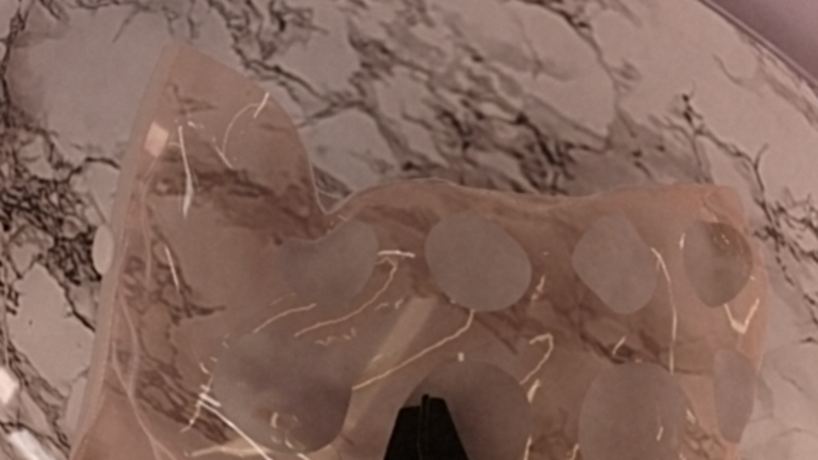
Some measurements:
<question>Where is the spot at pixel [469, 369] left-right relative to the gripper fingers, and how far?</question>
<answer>Right: 0.5 inches</answer>
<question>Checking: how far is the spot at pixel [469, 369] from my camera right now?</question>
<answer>4.2 inches</answer>
